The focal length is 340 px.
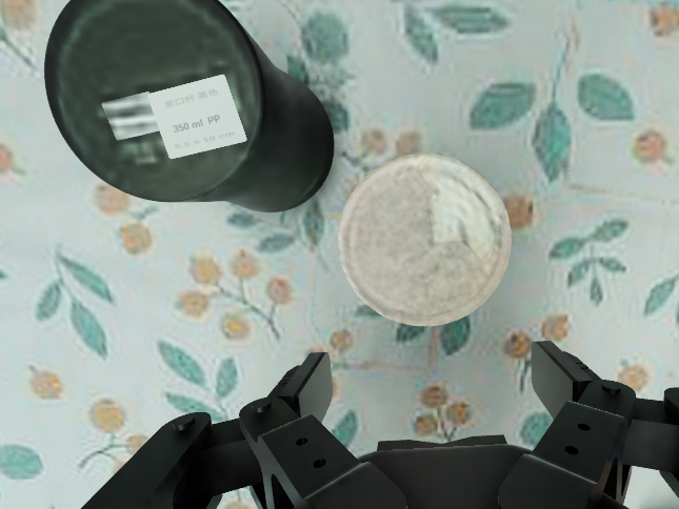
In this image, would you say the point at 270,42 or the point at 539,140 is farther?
the point at 270,42

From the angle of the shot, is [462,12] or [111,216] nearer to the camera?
[462,12]

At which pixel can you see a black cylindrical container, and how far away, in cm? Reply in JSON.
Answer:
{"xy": [176, 52], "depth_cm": 14.6}

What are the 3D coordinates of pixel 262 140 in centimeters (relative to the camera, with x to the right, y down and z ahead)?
(-2.4, -4.5, 14.7)

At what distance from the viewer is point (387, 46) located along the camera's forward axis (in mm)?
215

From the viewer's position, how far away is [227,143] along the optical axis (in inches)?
5.72

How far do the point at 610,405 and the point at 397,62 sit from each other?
218 mm

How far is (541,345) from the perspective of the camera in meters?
0.11

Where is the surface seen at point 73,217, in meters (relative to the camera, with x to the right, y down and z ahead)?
(-0.166, -0.024, 0.282)

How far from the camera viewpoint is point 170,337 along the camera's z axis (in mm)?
278

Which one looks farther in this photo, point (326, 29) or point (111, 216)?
point (111, 216)

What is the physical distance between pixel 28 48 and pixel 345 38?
0.652 ft

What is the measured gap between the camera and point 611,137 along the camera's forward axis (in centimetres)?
18.4

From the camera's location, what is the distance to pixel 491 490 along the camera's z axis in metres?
0.06

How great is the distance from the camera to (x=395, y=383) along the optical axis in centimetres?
24.1

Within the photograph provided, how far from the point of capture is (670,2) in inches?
6.58

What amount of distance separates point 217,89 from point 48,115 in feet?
0.62

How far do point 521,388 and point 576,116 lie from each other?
0.19 metres
